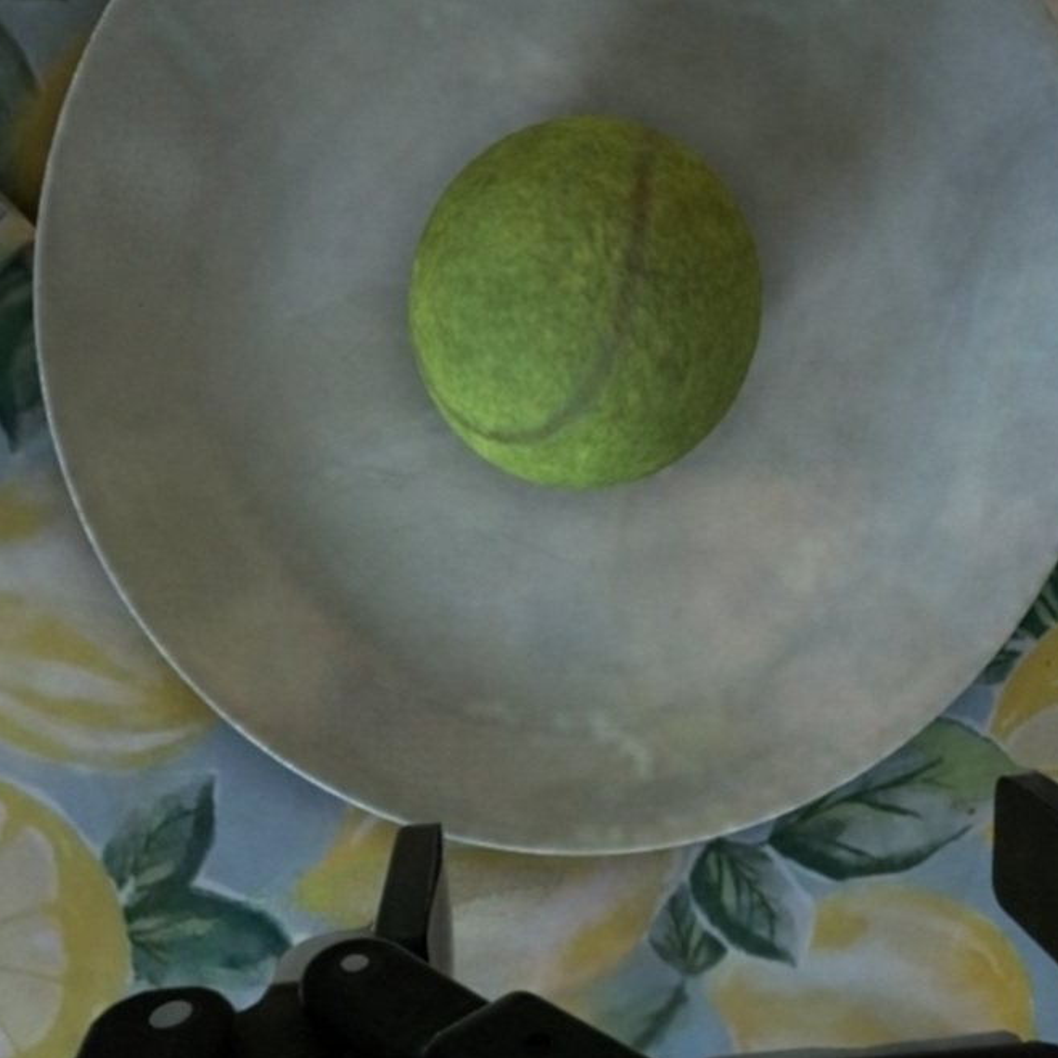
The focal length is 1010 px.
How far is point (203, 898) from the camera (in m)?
0.245
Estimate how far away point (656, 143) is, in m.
0.169
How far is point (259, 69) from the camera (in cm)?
20.8
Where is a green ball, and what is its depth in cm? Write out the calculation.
Pixel: (592, 325)
Edge pixels: (585, 116), (585, 488)
Apparent span = 488 − 116 = 372 px
Actual span ≈ 6.2 cm
Depth = focal length × actual span ÷ apparent span = 1010 × 6.2 ÷ 372 = 16.8 cm
